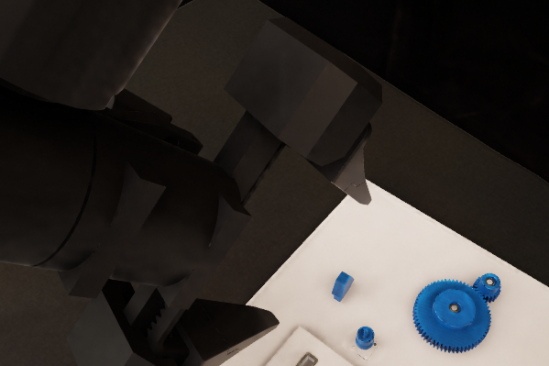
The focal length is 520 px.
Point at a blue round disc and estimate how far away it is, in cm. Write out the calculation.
Position in the image: (449, 329)
Edges: (419, 292), (482, 339)
Size in the image = sqrt((482 - 419)^2 + (339 - 292)^2) = 79 px
Physical size: about 6.2 cm
Distance from the camera = focal length * physical size / size in the image = 520 * 6.2 / 79 = 40.8 cm
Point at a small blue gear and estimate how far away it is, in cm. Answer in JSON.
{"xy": [487, 290], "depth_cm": 42.6}
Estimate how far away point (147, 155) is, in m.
0.177
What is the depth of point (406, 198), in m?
0.505
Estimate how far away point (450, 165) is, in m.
0.523
